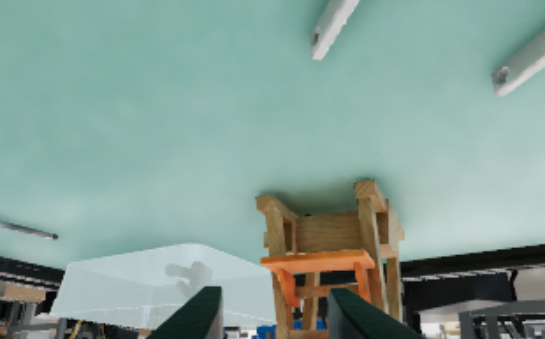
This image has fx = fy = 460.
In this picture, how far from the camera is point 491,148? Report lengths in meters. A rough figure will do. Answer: about 0.29m
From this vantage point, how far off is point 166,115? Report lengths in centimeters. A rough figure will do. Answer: about 26cm
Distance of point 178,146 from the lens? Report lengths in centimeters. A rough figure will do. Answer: about 29cm
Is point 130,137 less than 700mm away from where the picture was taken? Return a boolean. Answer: true
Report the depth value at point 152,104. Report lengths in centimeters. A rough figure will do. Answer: about 25cm
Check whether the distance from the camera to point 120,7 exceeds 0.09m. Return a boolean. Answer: true
